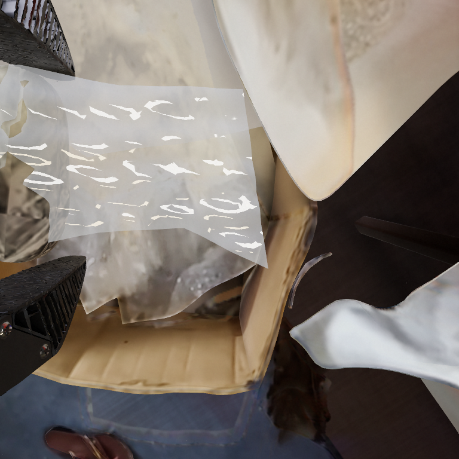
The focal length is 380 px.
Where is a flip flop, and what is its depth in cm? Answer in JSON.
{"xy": [108, 441], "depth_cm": 99.8}
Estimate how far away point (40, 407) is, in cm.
99.4
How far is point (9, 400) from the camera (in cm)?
98.7
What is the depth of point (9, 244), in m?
0.158
